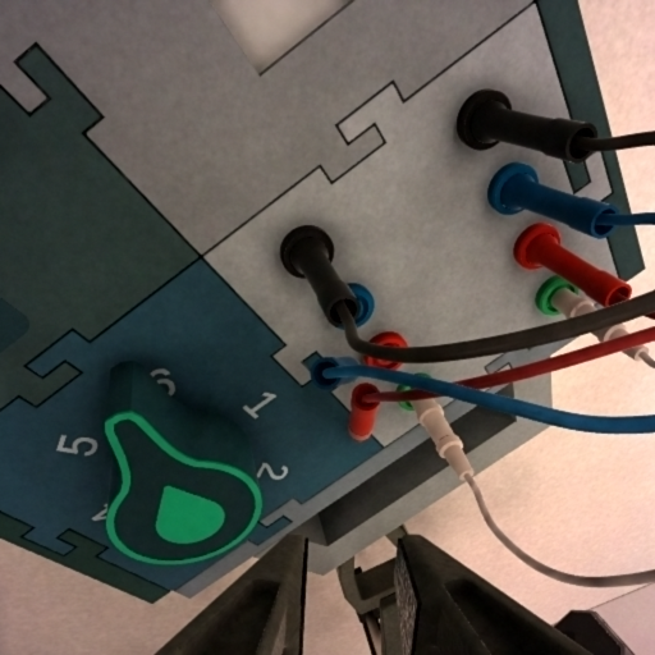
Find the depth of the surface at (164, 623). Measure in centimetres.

34.8 cm

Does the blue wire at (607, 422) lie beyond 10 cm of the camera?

no

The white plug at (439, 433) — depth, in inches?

6.3 in

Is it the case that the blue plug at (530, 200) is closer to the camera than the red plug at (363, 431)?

yes

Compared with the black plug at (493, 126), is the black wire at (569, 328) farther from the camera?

no

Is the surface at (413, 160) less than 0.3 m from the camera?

yes

